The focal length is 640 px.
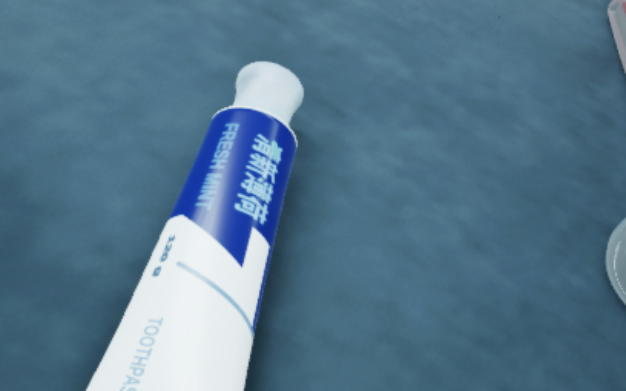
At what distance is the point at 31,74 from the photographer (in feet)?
0.94

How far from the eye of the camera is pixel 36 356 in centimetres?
21.0

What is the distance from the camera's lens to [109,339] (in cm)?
21.7

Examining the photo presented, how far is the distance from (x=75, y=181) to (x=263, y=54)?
0.11 meters

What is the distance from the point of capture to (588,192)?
11.55 inches

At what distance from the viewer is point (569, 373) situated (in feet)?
0.77

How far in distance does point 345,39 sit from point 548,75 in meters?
0.11

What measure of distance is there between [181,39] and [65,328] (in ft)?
0.52

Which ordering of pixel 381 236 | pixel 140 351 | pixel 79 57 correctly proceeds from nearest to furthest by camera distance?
pixel 140 351 < pixel 381 236 < pixel 79 57

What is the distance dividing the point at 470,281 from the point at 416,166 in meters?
0.06

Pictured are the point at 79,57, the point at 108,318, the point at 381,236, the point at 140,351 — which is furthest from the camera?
the point at 79,57

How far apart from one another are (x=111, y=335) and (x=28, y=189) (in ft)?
0.23

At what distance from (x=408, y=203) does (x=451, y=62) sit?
0.331 feet

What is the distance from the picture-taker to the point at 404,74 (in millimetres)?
324

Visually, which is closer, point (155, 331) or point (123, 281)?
point (155, 331)

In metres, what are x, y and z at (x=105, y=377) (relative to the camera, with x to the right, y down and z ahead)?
(-0.063, 0.055, 0.194)

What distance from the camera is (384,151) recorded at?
290 mm

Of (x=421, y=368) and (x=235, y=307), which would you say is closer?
(x=235, y=307)

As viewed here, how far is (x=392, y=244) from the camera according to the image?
25.9 centimetres

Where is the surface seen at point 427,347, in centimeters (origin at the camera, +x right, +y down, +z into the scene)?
(4.2, 5.6, 23.3)

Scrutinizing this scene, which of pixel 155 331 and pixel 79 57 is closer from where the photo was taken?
pixel 155 331

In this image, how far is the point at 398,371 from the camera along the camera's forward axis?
22.5 cm

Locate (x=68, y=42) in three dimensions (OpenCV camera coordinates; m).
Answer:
(-0.113, -0.071, 0.302)
